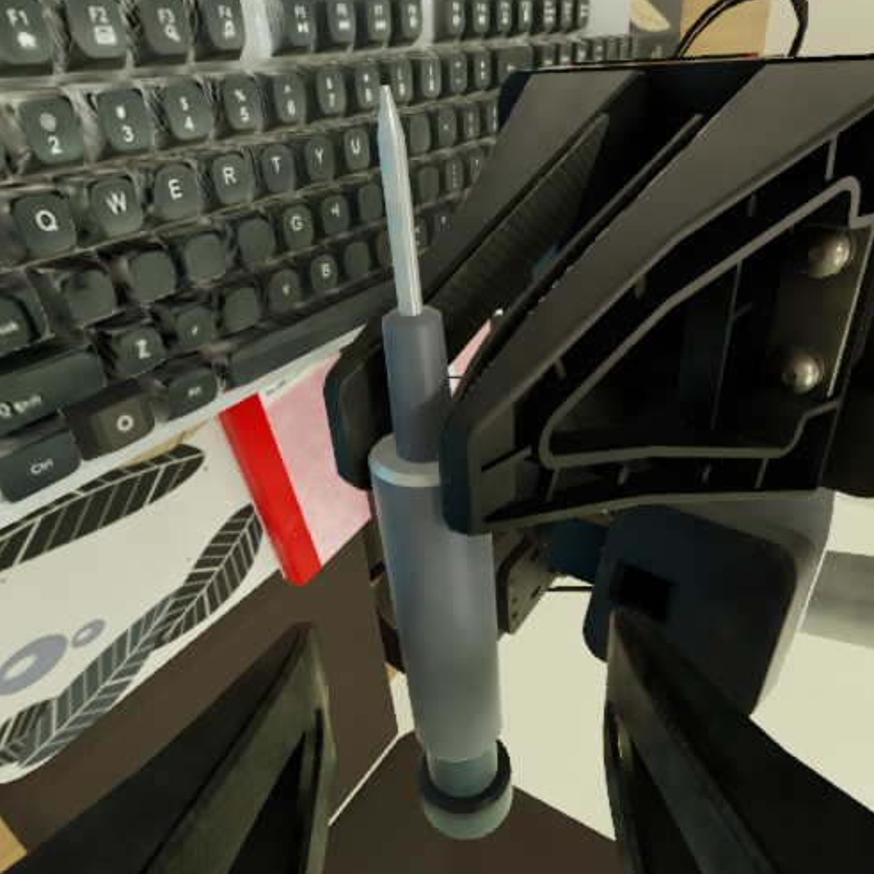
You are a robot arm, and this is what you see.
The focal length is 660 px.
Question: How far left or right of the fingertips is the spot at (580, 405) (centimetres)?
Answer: Right by 2.2 cm.

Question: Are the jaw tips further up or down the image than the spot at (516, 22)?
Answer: Down.

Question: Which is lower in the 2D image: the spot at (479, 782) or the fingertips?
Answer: The spot at (479, 782).

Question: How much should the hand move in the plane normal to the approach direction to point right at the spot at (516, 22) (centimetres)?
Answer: Right by 2.7 cm; up by 9.4 cm.

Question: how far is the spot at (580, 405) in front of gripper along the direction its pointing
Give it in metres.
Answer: 0.041 m.

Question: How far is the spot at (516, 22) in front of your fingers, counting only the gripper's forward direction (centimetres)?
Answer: 28.3 cm.

